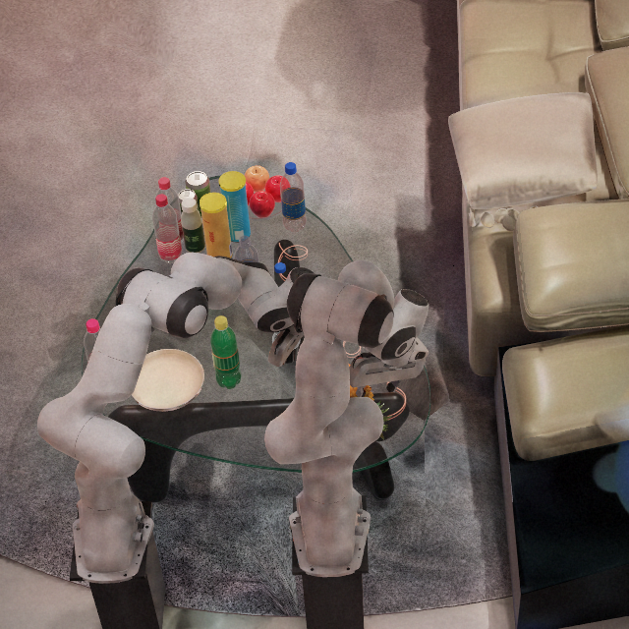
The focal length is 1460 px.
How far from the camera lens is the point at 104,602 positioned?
11.417ft

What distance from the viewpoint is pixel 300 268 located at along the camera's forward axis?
3.44 metres

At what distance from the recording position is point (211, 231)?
12.570ft

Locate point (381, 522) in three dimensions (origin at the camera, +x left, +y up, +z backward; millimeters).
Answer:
(-175, -540, -3785)

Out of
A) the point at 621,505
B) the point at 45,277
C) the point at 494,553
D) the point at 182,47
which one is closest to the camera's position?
the point at 621,505

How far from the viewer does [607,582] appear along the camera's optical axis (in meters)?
3.40

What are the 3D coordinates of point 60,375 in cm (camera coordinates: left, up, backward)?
(73.0, -17.6, -418.4)

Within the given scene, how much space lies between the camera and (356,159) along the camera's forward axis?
474.0 cm

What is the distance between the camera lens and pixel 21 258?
4516 mm

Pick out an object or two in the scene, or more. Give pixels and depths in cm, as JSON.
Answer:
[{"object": "green soda bottle", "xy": [228, 374], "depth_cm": 357.2}, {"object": "small bottle", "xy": [198, 236], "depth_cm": 390.3}, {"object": "red apple", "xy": [261, 200], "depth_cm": 397.4}, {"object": "yellow chips can", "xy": [220, 222], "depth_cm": 381.2}, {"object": "cream plate", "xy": [175, 374], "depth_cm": 366.0}, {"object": "clear bottle", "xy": [171, 240], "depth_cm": 385.7}]

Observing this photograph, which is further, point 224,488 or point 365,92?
point 365,92

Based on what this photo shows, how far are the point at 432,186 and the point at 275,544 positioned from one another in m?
1.42

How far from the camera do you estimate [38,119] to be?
4.97m

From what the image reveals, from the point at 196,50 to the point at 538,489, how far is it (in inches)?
92.18

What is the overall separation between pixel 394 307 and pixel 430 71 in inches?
76.04

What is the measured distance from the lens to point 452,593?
3.63 metres

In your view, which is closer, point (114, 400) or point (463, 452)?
point (114, 400)

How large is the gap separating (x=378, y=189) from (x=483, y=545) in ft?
4.50
